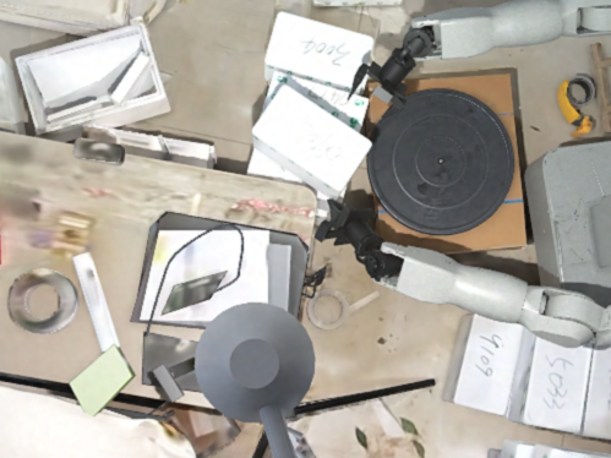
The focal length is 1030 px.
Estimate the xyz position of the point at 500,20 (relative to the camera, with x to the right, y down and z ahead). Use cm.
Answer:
(43.1, -46.1, 229.3)

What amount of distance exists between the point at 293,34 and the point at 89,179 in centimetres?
63.5

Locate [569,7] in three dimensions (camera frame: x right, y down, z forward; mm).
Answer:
(588, -491, 2302)

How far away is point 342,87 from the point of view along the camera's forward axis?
8.723 feet

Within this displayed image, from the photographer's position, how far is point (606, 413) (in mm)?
2567

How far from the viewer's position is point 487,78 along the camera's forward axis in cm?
284.0

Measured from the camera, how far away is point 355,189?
2.960 m

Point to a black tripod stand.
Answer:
(249, 364)

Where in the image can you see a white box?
(295,134)

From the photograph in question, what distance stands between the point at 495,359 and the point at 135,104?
1.180 m

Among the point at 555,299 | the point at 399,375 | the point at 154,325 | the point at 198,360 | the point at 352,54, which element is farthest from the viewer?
the point at 399,375

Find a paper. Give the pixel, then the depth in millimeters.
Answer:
[223,255], 2374 millimeters

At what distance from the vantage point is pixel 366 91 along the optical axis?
2854 mm

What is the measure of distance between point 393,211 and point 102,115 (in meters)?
0.820

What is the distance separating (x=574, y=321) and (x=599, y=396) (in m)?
0.451

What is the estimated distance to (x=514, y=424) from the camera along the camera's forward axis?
2903 mm

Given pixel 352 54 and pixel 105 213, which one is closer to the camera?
pixel 105 213

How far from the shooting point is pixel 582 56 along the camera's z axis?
3.032 m

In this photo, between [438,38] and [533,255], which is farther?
[533,255]

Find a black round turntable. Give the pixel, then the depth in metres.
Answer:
(441,140), 2.798 metres

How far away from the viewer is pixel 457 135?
2802mm
